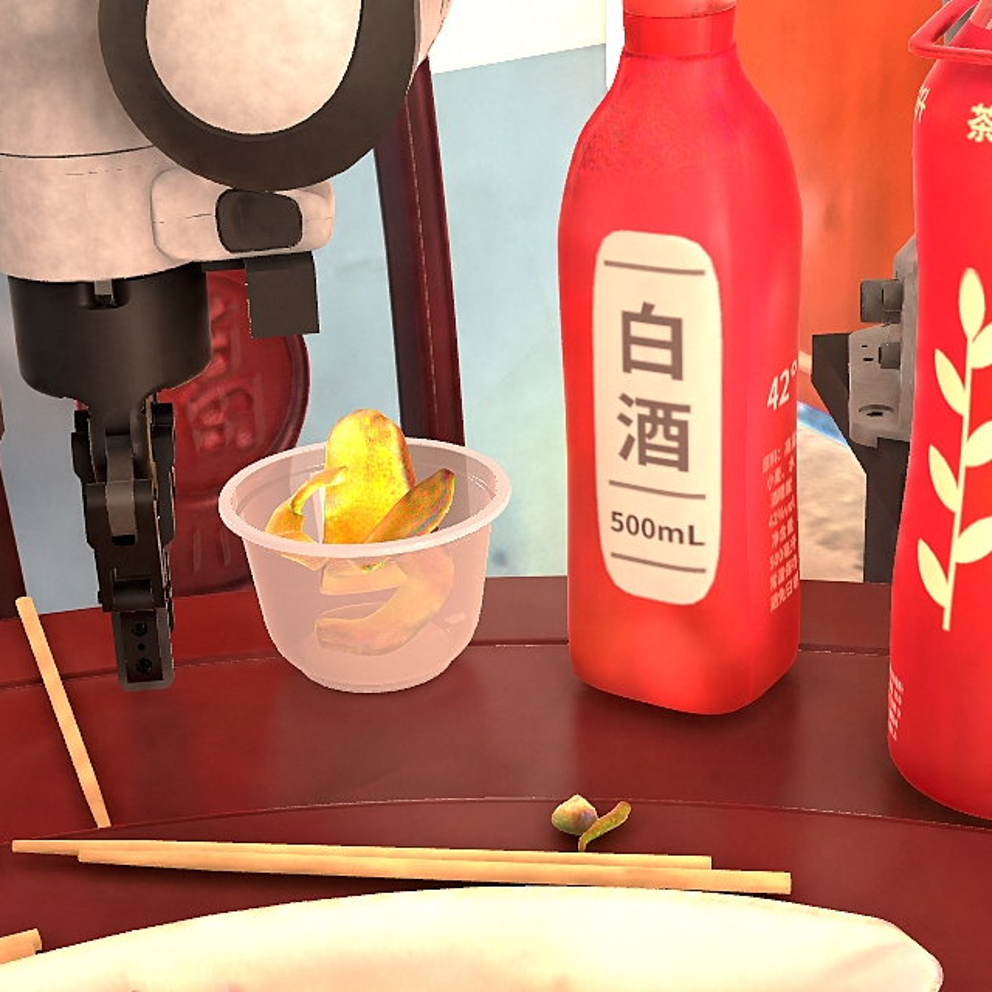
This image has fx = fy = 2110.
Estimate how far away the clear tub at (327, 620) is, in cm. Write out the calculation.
Physical size ≈ 9.5 cm
Edge pixels: (251, 572), (486, 559)
Apparent size = √((486 − 251)² + (572 − 559)²) = 235 px
Distance from the camera = focal length × physical size / apparent size = 2110 × 9.5 / 235 = 85.3 cm
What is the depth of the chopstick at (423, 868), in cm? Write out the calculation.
Physical size ≈ 22.4 cm
Edge pixels: (79, 854), (790, 883)
Apparent size = √((790 − 79)² + (883 − 854)²) = 712 px
Distance from the camera = focal length × physical size / apparent size = 2110 × 22.4 / 712 = 66.4 cm
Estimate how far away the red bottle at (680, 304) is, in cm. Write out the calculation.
Physical size ≈ 26.2 cm
Edge pixels: (680, 17), (680, 711)
Apparent size = 711 − 17 = 694 px
Distance from the camera = focal length × physical size / apparent size = 2110 × 26.2 / 694 = 79.7 cm
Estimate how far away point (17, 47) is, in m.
0.733
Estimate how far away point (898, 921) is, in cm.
62.9
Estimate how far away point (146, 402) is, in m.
0.796
